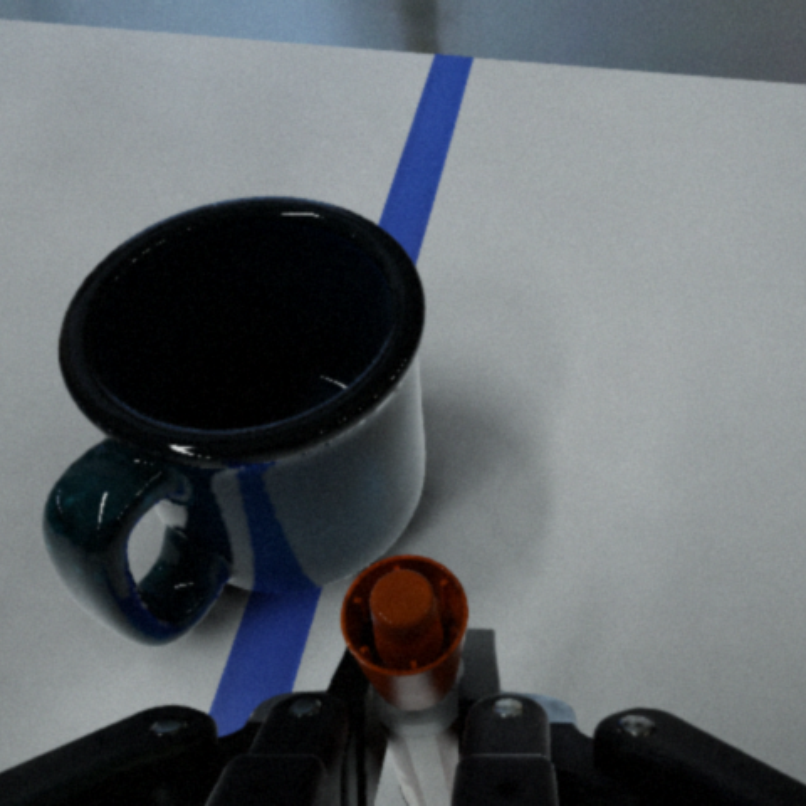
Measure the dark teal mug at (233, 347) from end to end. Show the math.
Real span ~ 12.4 cm
Edges: (231, 583), (235, 198)
Span in pixels = sqrt((235 - 231)**2 + (583 - 198)**2) = 385 px
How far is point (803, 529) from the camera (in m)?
0.298
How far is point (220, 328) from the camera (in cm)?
29.1
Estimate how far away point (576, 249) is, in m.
0.390
